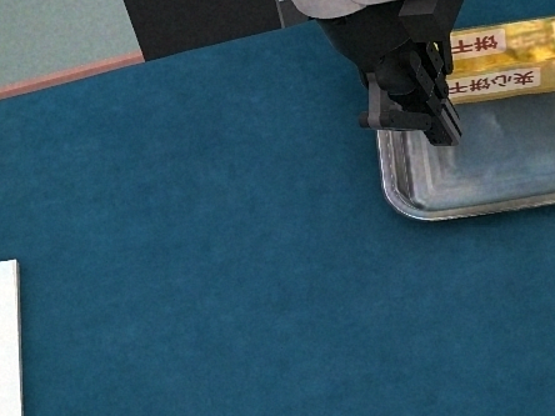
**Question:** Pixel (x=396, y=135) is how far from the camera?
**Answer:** 1.23 m

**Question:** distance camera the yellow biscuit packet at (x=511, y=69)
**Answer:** 1.20 m

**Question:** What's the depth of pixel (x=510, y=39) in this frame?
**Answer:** 1.21 m

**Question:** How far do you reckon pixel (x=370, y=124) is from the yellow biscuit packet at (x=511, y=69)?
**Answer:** 0.20 m

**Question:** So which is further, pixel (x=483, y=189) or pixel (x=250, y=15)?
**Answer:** Pixel (x=250, y=15)

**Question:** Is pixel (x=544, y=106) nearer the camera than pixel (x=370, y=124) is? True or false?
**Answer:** False

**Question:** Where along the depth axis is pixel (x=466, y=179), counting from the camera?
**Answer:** 1.20 m

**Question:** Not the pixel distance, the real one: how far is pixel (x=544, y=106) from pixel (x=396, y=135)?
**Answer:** 0.12 m

